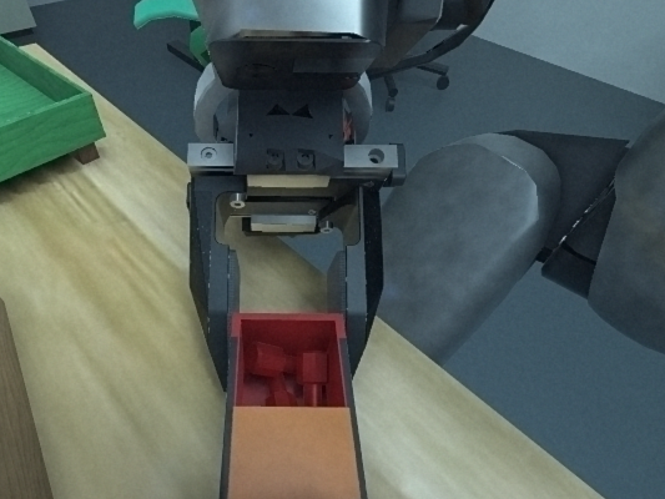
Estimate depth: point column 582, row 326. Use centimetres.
111.6
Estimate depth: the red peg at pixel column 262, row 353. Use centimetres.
12.0
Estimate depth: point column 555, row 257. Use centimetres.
24.9
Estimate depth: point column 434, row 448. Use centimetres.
13.0
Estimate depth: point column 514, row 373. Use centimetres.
96.2
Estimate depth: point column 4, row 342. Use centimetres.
11.7
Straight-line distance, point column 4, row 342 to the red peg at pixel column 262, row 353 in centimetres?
10.3
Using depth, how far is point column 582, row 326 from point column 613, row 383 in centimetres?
16.9
